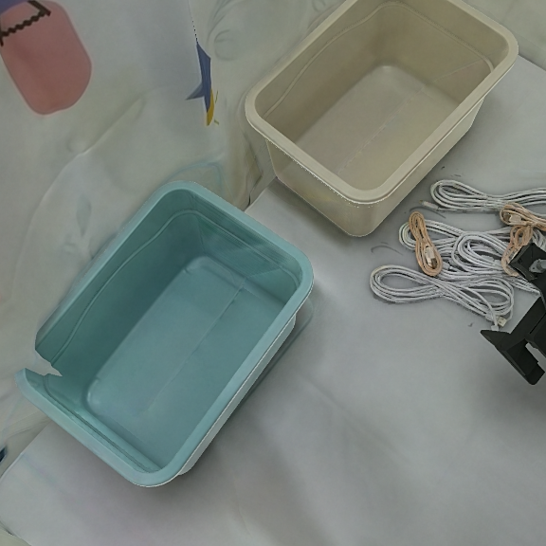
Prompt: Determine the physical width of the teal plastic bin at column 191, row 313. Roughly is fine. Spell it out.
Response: thirty-one centimetres

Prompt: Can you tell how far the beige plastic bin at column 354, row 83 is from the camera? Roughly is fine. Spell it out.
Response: one hundred nine centimetres

